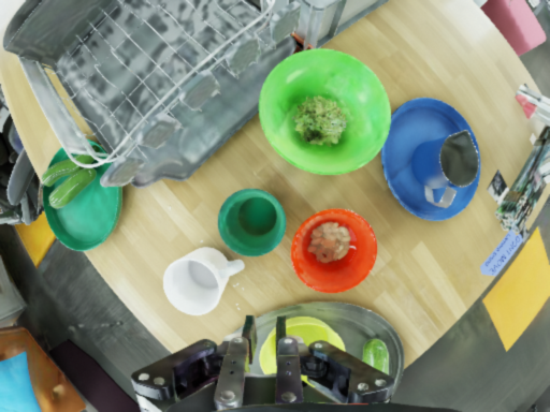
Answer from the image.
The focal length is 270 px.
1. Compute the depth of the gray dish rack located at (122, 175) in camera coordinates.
The gray dish rack located at (122, 175) sits about 266 mm away.
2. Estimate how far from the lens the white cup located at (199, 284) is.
It's 377 mm away.
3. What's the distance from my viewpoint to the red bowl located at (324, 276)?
It's about 354 mm away.
